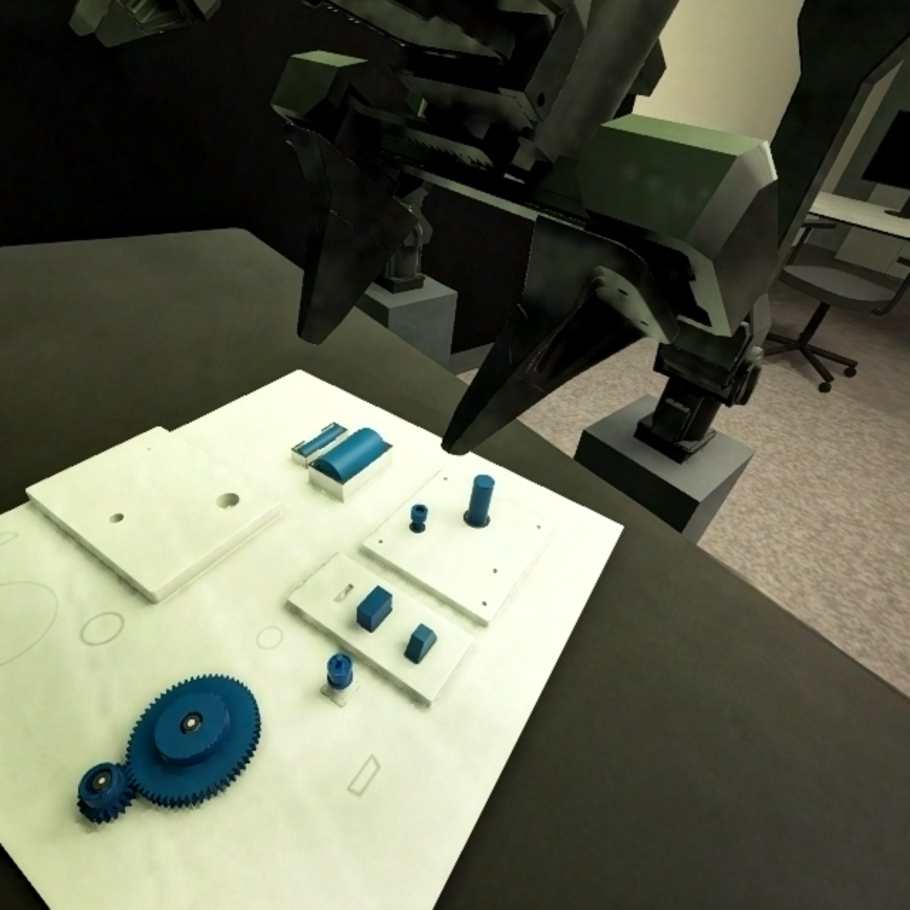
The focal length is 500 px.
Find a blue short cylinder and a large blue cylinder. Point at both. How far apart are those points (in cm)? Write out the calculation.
Blue short cylinder: pixel (478, 494), depth ≈ 37.7 cm
Large blue cylinder: pixel (337, 462), depth ≈ 40.2 cm
Difference in the image plane ≈ 11.5 cm
Depth difference = 40.2 − 37.7 = 2.5 cm
Distance = √(difference in the image plane² + depth difference²) = √(11.5² + 2.5²) = 11.8 cm
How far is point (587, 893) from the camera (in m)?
0.240
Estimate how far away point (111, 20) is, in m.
0.413
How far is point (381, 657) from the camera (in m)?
0.304
